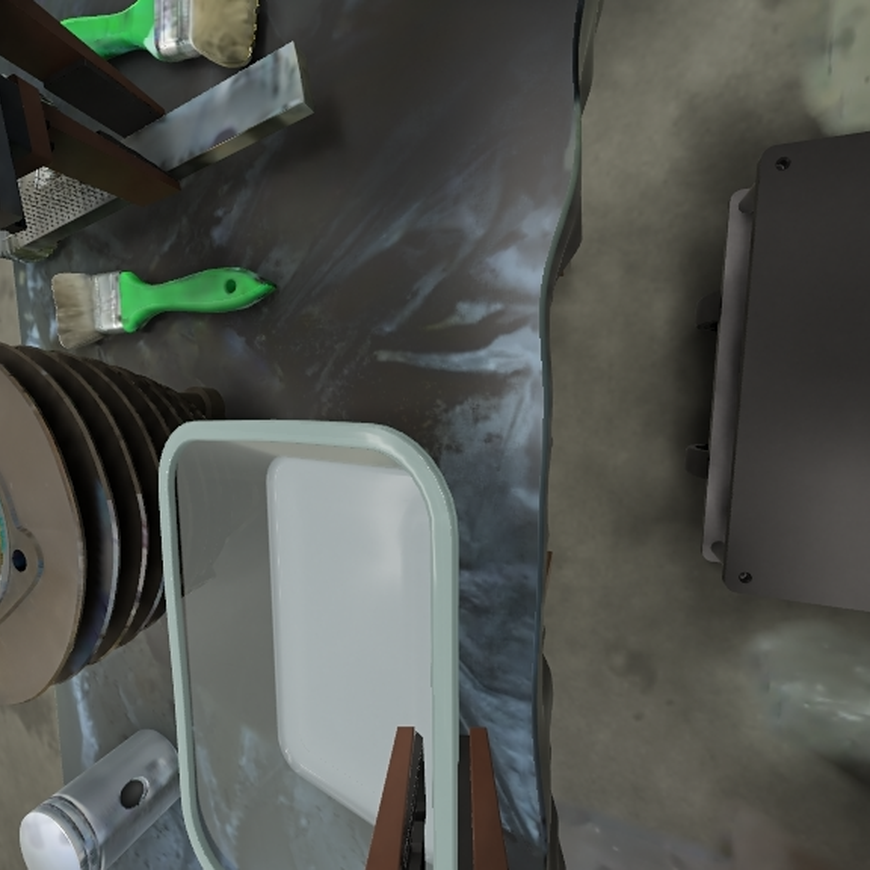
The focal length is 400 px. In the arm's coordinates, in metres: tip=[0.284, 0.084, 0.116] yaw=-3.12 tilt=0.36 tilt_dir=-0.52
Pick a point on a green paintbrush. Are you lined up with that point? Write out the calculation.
Green paintbrush: pixel (111, 302)
Going straight down, the gripper lands at: (511, 589)
Gap right in the image ≈ -0.252 m
Gap up in the image ≈ 0.153 m
Image right, in the arm's axes = (cos(yaw), sin(yaw)) = (cos(-3.12), sin(-3.12)) = (-1.000, -0.022)
Image up, in the arm's axes = (-sin(yaw), cos(yaw)) = (0.022, -1.000)
Move = gap right * image right + gap up * image up = -0.252 * (-1.000, -0.022) + 0.153 * (0.022, -1.000) = (0.255, -0.147) m
Target = tip + move = (0.284, 0.084) + (0.255, -0.147) = (0.539, -0.063) m
Length of the move = sqrt(0.255^2 + (-0.147)^2) = 0.294 m
Lined up (within 0.02 m)? 0.294 >= 0.02, so no
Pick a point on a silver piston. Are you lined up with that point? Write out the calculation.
Silver piston: pixel (117, 801)
Going straight down, the gripper lands at: (511, 589)
Gap right in the image ≈ -0.239 m
Gap up in the image ≈ -0.156 m
Image right, in the arm's axes = (cos(yaw), sin(yaw)) = (cos(-3.12), sin(-3.12)) = (-1.000, -0.022)
Image up, in the arm's axes = (-sin(yaw), cos(yaw)) = (0.022, -1.000)
Move = gap right * image right + gap up * image up = -0.239 * (-1.000, -0.022) + (-0.156) * (0.022, -1.000) = (0.236, 0.161) m
Target = tip + move = (0.284, 0.084) + (0.236, 0.161) = (0.520, 0.245) m
Length of the move = sqrt(0.236^2 + 0.161^2) = 0.286 m
Lined up (within 0.02 m)? 0.286 >= 0.02, so no
